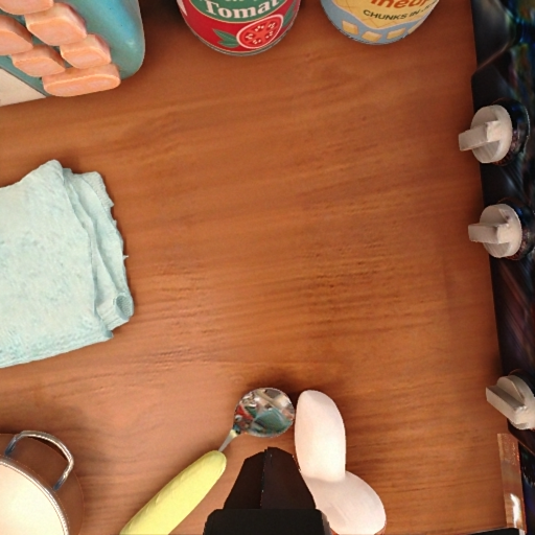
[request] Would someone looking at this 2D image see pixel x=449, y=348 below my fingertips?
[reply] no
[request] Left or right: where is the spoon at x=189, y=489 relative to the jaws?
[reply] left
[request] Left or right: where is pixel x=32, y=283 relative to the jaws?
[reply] left
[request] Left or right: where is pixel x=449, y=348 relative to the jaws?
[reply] right
